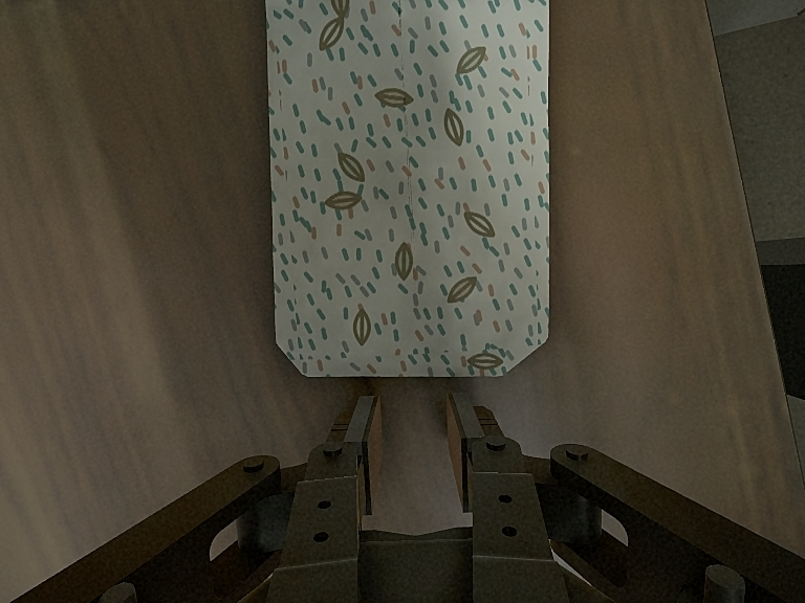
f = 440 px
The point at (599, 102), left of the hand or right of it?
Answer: Right
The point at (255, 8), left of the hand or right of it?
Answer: Left
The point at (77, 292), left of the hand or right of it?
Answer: Left
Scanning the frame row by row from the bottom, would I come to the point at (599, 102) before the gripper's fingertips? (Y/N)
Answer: N
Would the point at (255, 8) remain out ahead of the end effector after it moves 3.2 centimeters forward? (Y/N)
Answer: N
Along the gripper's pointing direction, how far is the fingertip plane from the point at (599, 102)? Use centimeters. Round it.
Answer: About 2 centimeters
